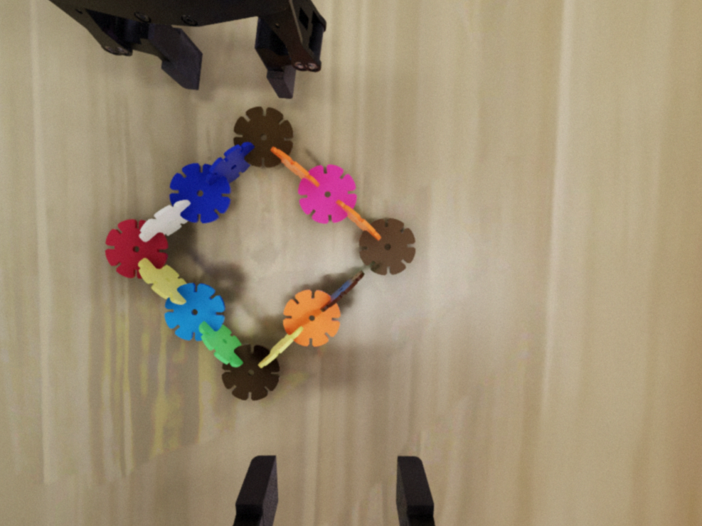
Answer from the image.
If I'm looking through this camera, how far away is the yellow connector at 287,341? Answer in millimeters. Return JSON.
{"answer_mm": 168}
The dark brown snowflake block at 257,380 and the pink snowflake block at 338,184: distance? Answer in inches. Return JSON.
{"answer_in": 4.7}
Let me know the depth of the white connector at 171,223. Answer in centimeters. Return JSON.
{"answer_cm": 17.7}
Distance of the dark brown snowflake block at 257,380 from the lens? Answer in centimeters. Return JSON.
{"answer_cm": 18.1}
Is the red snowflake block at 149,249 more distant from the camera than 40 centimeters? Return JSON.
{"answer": false}
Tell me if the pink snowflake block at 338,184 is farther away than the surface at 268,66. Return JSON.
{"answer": true}
